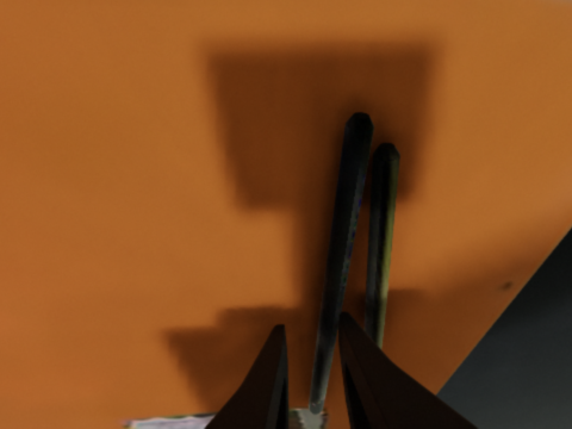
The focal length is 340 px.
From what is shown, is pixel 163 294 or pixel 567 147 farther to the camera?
pixel 163 294

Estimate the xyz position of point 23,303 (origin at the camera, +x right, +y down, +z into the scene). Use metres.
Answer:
(-0.073, 0.025, 0.104)

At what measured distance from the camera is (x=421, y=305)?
0.361ft

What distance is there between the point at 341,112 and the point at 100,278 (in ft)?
0.254

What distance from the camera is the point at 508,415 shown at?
0.323 metres

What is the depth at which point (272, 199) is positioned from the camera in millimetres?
82

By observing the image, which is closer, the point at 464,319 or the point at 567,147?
the point at 567,147

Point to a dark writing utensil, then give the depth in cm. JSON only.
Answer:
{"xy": [349, 168], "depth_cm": 7.1}

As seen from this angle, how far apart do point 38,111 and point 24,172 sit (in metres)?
0.016

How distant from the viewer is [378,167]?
72 mm

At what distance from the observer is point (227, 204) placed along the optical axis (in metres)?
0.083

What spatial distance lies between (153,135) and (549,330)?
288 millimetres

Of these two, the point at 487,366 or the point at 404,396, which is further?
the point at 487,366

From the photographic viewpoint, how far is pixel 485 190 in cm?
8.1

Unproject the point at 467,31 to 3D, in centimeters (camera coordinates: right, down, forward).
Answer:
(3.3, -3.3, 5.9)

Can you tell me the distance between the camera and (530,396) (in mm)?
298

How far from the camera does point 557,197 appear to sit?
83mm
